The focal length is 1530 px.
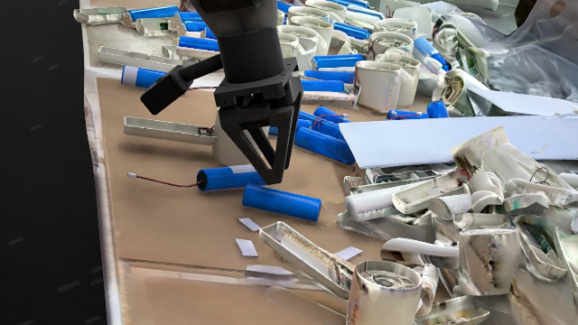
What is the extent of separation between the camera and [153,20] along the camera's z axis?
200.4cm

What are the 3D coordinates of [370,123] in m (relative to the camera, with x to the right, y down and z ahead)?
(0.087, -0.042, 1.624)

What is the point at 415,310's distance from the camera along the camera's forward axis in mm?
1250

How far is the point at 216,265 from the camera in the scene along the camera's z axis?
52.42 inches

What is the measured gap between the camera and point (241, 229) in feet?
4.654

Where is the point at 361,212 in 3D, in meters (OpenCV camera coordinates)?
(0.068, 0.047, 1.436)

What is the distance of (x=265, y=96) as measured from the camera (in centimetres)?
138.6

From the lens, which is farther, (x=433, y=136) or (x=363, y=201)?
(x=433, y=136)

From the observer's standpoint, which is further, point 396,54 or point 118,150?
point 396,54

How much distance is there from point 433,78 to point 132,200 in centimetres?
58.8

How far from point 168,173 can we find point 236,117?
0.147 metres

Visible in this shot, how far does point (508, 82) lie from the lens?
196.4cm

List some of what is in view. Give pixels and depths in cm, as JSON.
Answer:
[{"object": "blue battery", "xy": [260, 194], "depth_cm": 146.0}, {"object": "plastic casing fragment", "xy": [465, 150], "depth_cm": 147.1}, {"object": "white housing", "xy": [377, 304], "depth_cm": 123.0}]

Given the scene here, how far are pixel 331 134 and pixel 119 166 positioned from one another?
275 mm

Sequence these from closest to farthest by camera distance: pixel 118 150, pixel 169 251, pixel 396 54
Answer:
1. pixel 169 251
2. pixel 118 150
3. pixel 396 54

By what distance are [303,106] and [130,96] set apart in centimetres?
21.1

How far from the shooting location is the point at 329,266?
51.17 inches

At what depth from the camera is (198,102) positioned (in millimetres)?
1753
